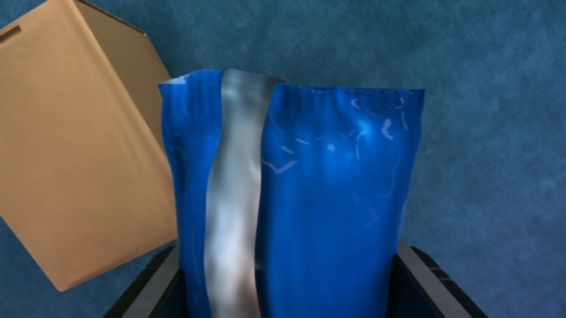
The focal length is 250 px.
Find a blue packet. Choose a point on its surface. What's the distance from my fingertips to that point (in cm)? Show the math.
Where the fingertips would meet: pixel (290, 260), depth ≈ 8.2 cm
Blue packet: pixel (267, 244), depth ≈ 5.8 cm
Forward = object depth - fingertip depth = 5.8 - 8.2 = -2.4 cm
Right of the fingertips ≈ -0.6 cm
Down from the fingertips ≈ -1.4 cm
Total distance = √(forward² + right² + down²) = √((-2.4)² + (-0.6)² + (-1.4)²) = 2.8 cm
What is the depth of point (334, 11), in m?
0.15
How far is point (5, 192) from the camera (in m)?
0.12
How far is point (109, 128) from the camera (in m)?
0.11
